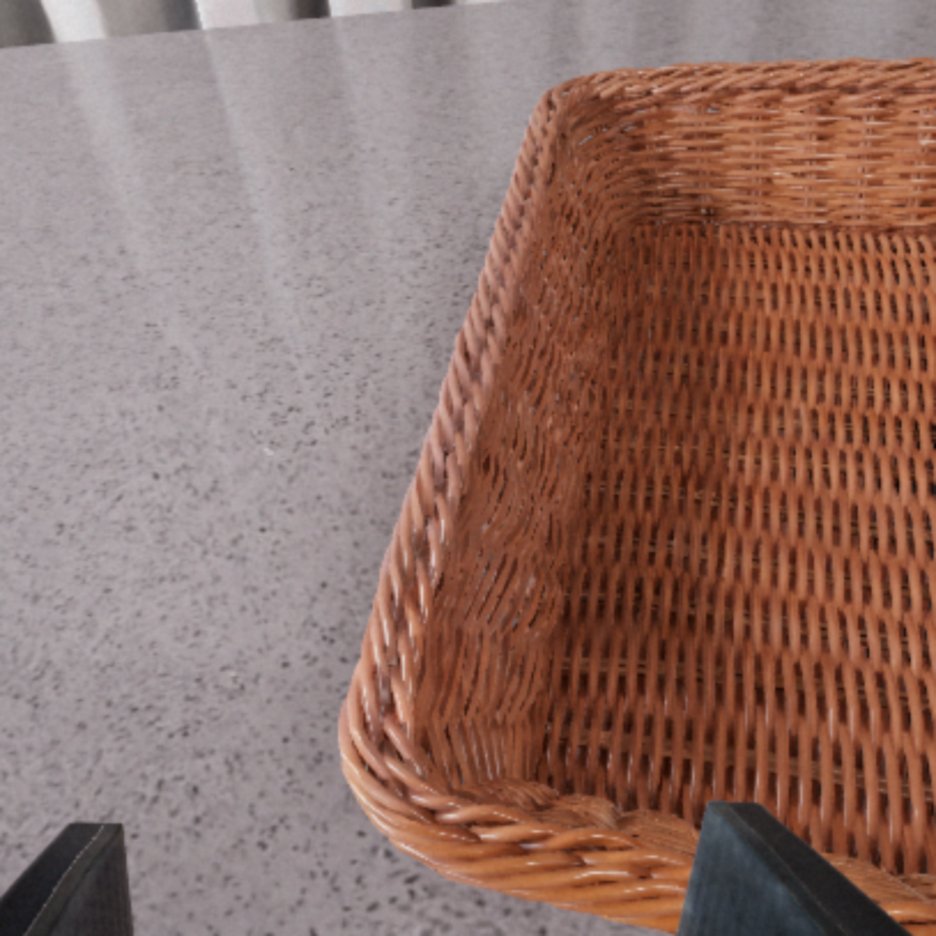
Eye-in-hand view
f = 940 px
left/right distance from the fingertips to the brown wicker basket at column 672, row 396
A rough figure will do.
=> Right: 11 cm.
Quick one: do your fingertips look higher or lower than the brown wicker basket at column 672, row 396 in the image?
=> Lower.
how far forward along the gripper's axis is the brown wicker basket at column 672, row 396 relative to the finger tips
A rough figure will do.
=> Approximately 25 cm.
